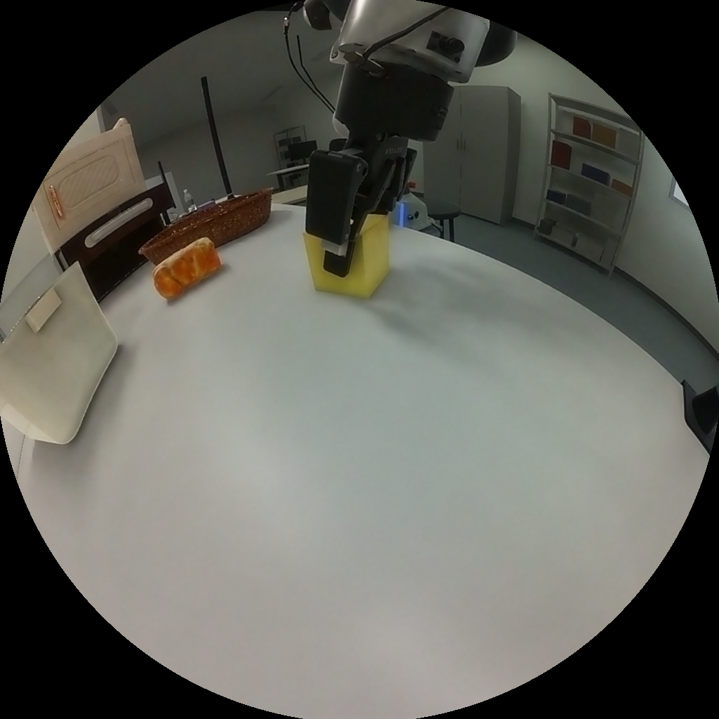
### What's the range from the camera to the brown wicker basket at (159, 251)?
The brown wicker basket at (159, 251) appears at a camera distance of 0.347 metres.

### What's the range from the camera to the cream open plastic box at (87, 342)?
The cream open plastic box at (87, 342) appears at a camera distance of 0.168 metres.

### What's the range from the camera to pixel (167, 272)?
Pixel (167, 272) appears at a camera distance of 0.262 metres.

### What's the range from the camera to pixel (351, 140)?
Pixel (351, 140) appears at a camera distance of 0.111 metres.

